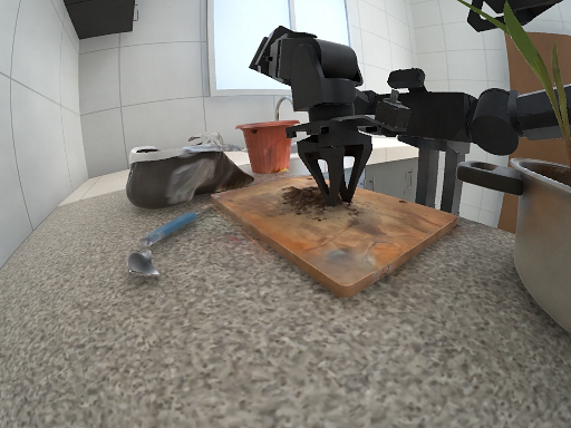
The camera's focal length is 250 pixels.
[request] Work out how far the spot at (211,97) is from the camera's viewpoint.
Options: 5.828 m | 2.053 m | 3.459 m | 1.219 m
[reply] 1.219 m
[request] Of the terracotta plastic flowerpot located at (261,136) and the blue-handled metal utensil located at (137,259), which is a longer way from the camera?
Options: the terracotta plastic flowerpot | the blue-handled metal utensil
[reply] the terracotta plastic flowerpot
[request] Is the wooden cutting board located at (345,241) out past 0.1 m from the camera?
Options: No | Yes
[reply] Yes
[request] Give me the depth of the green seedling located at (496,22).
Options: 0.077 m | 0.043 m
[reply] 0.077 m
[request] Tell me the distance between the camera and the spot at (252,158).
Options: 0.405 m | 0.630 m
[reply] 0.630 m
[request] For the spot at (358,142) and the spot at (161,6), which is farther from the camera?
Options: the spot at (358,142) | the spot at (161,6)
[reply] the spot at (161,6)
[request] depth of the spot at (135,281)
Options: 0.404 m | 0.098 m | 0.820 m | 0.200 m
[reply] 0.200 m
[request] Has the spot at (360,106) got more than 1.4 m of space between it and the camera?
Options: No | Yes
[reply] No
